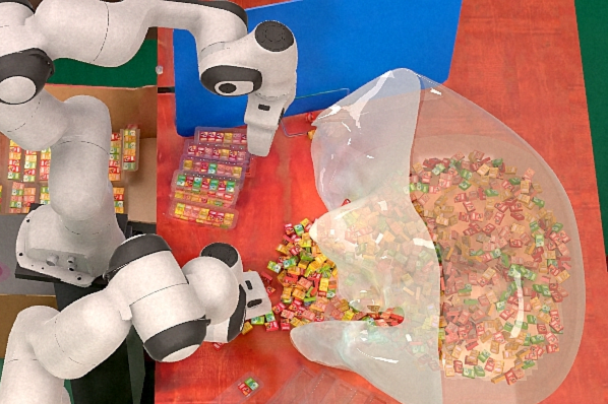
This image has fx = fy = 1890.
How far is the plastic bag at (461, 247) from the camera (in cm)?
390.4
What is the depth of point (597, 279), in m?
3.811
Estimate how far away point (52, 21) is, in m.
3.220
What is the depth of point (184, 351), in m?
3.095
